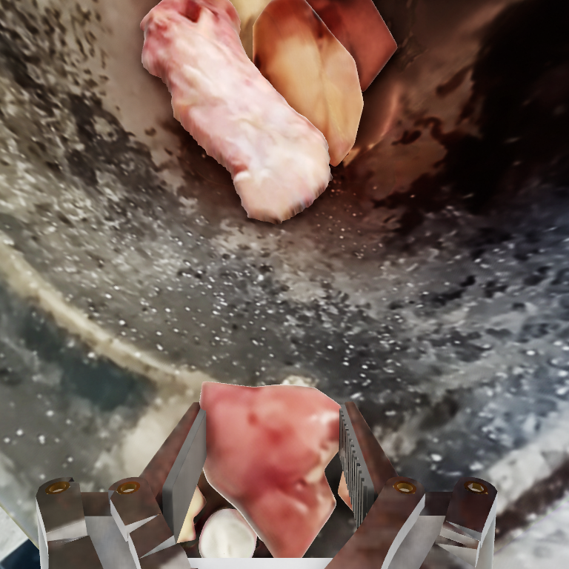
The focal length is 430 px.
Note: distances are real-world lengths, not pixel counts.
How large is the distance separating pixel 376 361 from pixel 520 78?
248mm

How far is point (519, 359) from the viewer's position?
21.9 cm

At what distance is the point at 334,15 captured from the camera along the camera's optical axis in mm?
355

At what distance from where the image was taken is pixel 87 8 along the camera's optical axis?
30.2 cm

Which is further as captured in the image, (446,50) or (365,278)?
(446,50)

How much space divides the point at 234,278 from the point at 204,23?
0.19 m

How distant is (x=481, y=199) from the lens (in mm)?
319

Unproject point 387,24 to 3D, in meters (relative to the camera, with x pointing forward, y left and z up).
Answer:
(0.374, -0.091, 0.229)

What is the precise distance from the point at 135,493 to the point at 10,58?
0.28m

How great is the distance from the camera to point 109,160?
304 millimetres

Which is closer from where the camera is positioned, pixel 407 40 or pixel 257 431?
pixel 257 431

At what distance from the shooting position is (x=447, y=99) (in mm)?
362

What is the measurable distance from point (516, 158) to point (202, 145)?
0.24m

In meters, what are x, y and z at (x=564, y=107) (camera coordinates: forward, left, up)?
(0.297, -0.195, 0.124)

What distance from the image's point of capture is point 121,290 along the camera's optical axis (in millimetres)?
251

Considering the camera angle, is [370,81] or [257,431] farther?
[370,81]

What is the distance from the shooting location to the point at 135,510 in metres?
0.11
